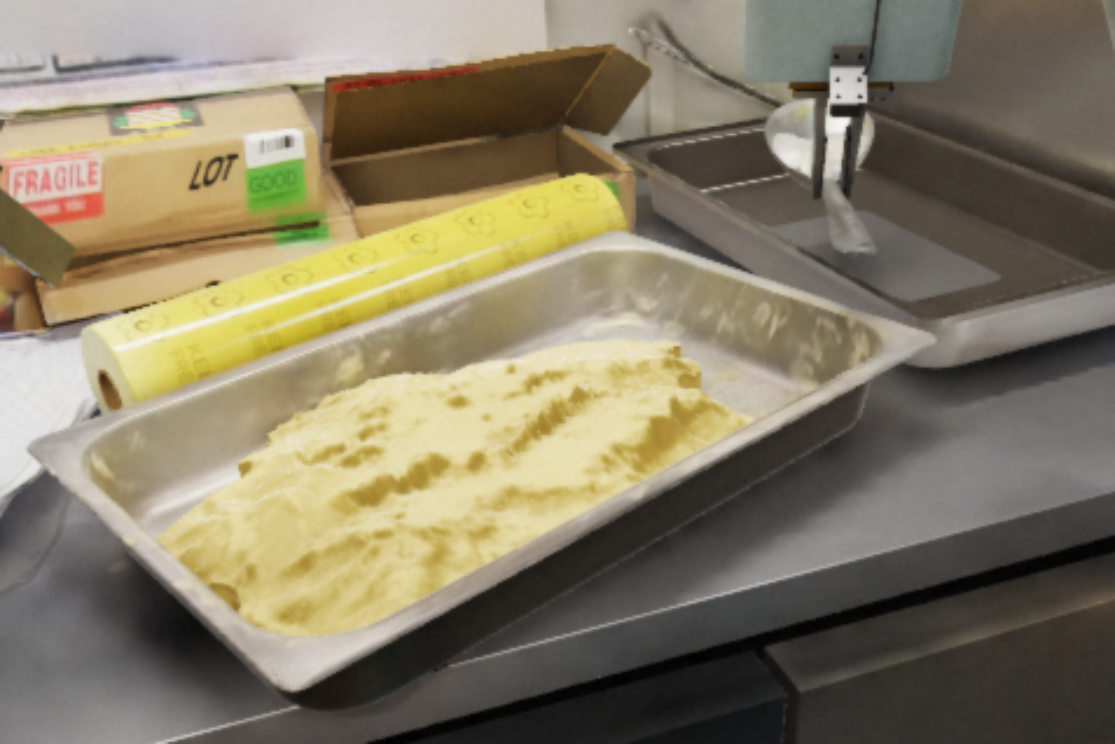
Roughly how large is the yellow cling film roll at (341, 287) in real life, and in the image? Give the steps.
Actual size ≈ 46.9 cm
Endpoints: (86, 373), (614, 197)
Apparent size = √((614 − 86)² + (373 − 197)²) = 557 px
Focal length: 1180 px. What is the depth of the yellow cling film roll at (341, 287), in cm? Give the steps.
Depth = focal length × actual size / apparent size = 1180 × 46.9 / 557 = 99.4 cm
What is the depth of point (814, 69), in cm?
89.7
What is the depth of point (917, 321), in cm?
86.7
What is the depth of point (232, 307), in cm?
85.7
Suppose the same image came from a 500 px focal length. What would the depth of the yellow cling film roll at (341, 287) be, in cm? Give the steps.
Depth = focal length × actual size / apparent size = 500 × 46.9 / 557 = 42.1 cm
